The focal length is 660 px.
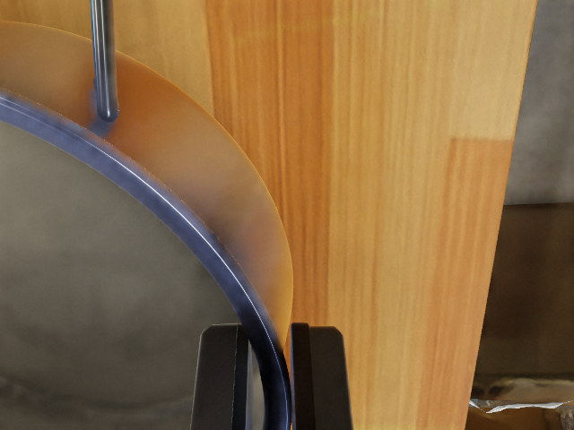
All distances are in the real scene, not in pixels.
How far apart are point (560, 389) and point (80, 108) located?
48.2 centimetres

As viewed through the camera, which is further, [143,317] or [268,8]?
[268,8]

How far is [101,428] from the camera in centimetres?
14.6

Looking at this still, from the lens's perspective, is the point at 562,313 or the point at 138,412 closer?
the point at 138,412

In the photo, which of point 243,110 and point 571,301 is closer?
point 243,110

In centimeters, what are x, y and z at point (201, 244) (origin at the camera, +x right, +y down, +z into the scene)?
(-1.0, 0.3, 7.9)

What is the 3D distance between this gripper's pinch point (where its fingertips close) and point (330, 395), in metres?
0.019

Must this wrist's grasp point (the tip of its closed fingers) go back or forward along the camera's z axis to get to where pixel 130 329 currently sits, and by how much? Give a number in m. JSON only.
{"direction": "forward", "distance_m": 0.034}

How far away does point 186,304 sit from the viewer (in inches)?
5.04

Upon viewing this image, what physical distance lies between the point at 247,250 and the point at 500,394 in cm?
44.1

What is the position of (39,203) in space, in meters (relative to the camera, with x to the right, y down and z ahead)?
(-0.045, -0.002, 0.120)

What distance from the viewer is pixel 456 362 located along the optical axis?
0.206 metres

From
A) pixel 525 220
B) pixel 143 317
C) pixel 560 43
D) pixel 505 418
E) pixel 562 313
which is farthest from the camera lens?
pixel 505 418

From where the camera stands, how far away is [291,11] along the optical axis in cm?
15.6

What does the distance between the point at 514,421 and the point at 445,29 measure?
0.927 meters

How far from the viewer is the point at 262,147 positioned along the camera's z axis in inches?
6.93

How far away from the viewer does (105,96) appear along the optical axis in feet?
0.262

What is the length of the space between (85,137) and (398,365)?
6.24 inches

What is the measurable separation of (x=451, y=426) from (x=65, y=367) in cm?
13.4

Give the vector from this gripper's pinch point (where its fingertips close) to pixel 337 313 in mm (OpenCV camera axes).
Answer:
(18, 7, 102)

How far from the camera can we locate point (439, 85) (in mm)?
160

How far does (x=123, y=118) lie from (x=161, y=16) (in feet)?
0.274

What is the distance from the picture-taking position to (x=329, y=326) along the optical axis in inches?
3.65

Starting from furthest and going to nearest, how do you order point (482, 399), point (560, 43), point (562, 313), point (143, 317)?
point (560, 43)
point (562, 313)
point (482, 399)
point (143, 317)

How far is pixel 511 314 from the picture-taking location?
583mm

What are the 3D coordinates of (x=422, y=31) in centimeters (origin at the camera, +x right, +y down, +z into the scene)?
(3.2, -4.3, 15.4)

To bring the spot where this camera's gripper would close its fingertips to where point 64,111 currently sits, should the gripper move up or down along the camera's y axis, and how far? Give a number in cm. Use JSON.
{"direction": "up", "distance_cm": 3.7}
